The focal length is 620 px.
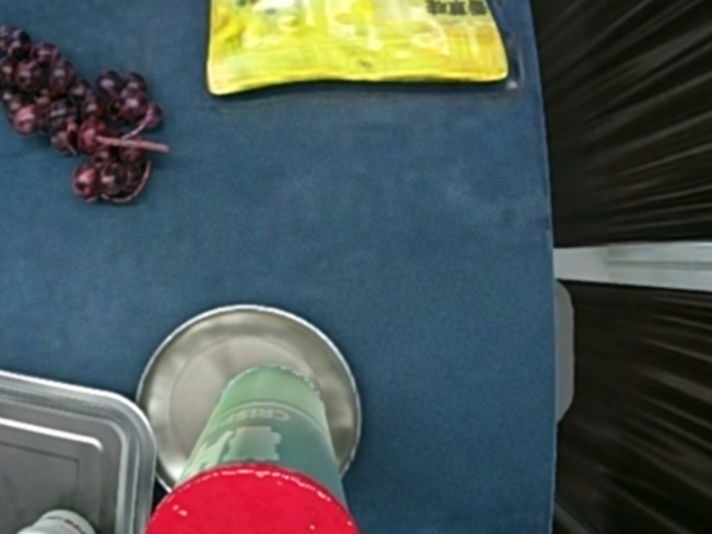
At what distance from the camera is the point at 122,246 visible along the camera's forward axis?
36.4 cm

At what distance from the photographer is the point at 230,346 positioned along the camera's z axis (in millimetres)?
370

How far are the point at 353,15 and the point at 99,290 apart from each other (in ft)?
0.745

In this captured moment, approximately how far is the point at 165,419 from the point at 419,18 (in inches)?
11.40

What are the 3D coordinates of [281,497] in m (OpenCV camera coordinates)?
(-0.021, 0.068, 0.174)

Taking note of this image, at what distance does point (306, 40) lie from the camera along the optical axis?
1.122 ft

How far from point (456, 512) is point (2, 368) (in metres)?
0.315

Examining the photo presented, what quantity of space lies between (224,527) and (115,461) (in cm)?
22.6

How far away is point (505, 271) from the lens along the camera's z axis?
0.390m

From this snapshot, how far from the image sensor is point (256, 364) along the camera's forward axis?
372 millimetres

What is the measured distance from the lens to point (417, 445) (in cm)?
38.4

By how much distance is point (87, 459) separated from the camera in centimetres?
35.9

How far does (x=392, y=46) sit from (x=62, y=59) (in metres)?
0.201

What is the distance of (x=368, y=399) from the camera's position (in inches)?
14.98

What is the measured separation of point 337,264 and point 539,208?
13.6 cm

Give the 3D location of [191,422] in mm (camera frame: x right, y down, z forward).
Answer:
(-101, 97, 367)

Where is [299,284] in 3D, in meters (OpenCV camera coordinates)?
(-0.034, 0.011, 0.376)

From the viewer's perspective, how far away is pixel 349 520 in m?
0.176
